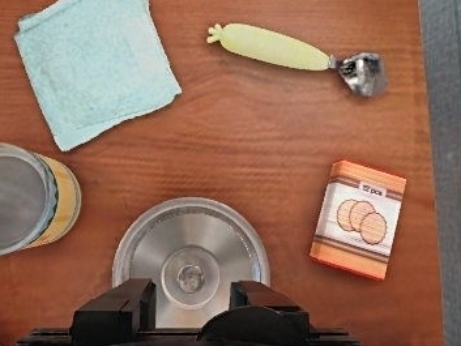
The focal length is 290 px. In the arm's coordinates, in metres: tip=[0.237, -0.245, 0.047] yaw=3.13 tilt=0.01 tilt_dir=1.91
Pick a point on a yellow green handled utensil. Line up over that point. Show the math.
Yellow green handled utensil: at (273, 46)
Spot straight below the gripper: (193, 280)
Error right in the image: about 0.059 m
Error up in the image: about 0.163 m
Image right, in the arm's axes = (cos(yaw), sin(yaw)) = (cos(3.13), sin(3.13)) = (-1.000, 0.012)
Image up, in the arm's axes = (-sin(yaw), cos(yaw)) = (-0.012, -1.000)
Move = error right * image right + error up * image up = 0.059 * (-1.000, 0.012) + 0.163 * (-0.012, -1.000) = (-0.061, -0.162) m
Goal = tip + move = (0.237, -0.245) + (-0.061, -0.162) = (0.176, -0.407) m
Distance to move = sqrt((-0.061)^2 + (-0.162)^2) = 0.173 m
Already lined up (within 0.02 m)? 0.173 >= 0.02, so no
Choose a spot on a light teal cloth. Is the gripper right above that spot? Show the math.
Light teal cloth: at (82, 93)
Spot straight below the gripper: (193, 280)
Error right in the image: about -0.086 m
Error up in the image: about 0.132 m
Image right, in the arm's axes = (cos(yaw), sin(yaw)) = (cos(3.13), sin(3.13)) = (-1.000, 0.012)
Image up, in the arm's axes = (-sin(yaw), cos(yaw)) = (-0.012, -1.000)
Move = error right * image right + error up * image up = -0.086 * (-1.000, 0.012) + 0.132 * (-0.012, -1.000) = (0.084, -0.133) m
Goal = tip + move = (0.237, -0.245) + (0.084, -0.133) = (0.321, -0.378) m
Distance to move = sqrt(0.084^2 + (-0.133)^2) = 0.157 m
Lined up (within 0.02 m)? 0.157 >= 0.02, so no
